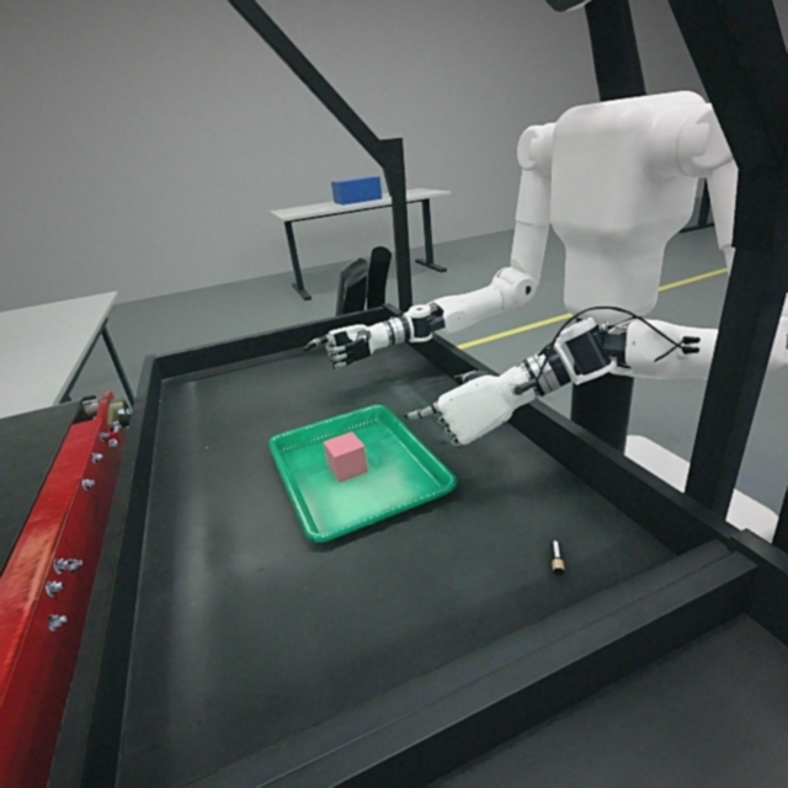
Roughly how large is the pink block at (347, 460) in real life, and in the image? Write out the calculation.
Physical size ~ 7.9 cm
Edge pixels: (339, 437), (353, 477)
Apparent size = sqrt((353 - 339)**2 + (477 - 437)**2) = 42 px
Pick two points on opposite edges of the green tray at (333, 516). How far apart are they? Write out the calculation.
Physical size ~ 26.0 cm
Edge pixels: (289, 493), (421, 441)
Apparent size = sqrt((421 - 289)**2 + (493 - 441)**2) = 142 px
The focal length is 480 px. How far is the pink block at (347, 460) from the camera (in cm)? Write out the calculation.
Distance from the camera = focal length * physical size / apparent size = 480 * 7.9 / 42 = 90.3 cm
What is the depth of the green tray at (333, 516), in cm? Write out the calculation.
Distance from the camera = focal length * physical size / apparent size = 480 * 26.0 / 142 = 87.9 cm
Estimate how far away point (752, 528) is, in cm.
120.8
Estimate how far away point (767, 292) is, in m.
0.496
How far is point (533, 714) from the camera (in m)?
0.481
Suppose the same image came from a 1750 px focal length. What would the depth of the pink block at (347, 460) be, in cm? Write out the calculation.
Distance from the camera = focal length * physical size / apparent size = 1750 * 7.9 / 42 = 329.2 cm
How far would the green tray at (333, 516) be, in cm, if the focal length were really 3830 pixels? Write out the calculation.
Distance from the camera = focal length * physical size / apparent size = 3830 * 26.0 / 142 = 701.3 cm
